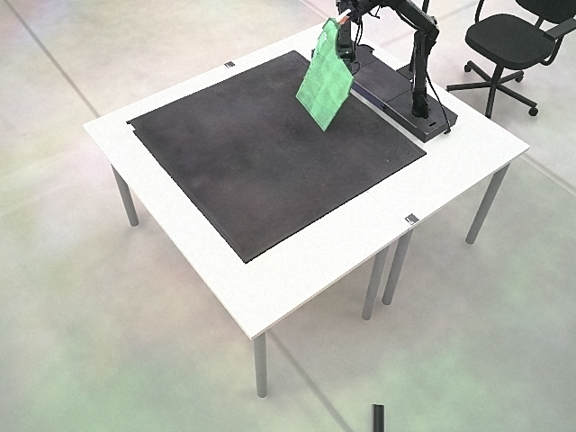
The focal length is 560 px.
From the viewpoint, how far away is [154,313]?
2801mm

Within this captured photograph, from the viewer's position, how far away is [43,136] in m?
3.605

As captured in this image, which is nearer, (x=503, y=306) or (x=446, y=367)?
(x=446, y=367)

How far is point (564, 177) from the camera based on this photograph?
3441mm

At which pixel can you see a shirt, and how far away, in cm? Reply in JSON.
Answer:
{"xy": [320, 94], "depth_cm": 241.2}

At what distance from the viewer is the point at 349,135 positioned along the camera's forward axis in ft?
8.406

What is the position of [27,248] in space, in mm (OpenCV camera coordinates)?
(-1419, 179, 3040)

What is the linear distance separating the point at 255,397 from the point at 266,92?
1.447 meters

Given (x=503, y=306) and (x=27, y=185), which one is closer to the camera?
(x=503, y=306)

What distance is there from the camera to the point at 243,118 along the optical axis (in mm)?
2626

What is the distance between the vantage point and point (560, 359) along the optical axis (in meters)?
2.679

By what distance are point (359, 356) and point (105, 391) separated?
1185 mm

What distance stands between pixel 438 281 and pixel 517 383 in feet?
2.030

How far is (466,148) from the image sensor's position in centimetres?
253.5

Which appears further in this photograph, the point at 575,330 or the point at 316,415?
the point at 575,330

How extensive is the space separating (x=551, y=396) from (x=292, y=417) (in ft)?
3.886

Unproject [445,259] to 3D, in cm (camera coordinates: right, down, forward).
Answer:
(85.1, 23.6, 303.7)

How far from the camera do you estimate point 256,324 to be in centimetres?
195.8
